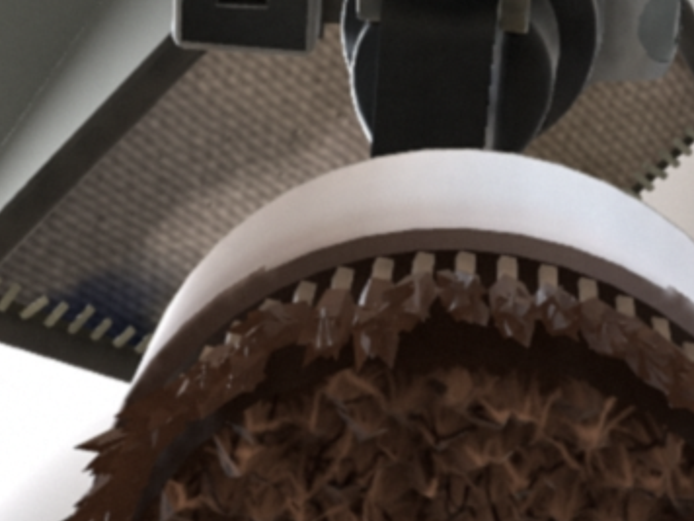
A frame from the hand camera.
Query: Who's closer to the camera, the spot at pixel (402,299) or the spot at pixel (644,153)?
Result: spot at pixel (402,299)
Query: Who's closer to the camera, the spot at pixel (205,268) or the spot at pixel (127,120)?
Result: spot at pixel (205,268)
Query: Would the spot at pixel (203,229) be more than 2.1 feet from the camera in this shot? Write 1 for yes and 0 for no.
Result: 1
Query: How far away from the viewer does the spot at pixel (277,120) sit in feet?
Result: 4.1
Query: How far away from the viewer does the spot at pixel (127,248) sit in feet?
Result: 4.2
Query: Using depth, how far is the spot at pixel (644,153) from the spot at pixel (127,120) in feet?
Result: 1.5
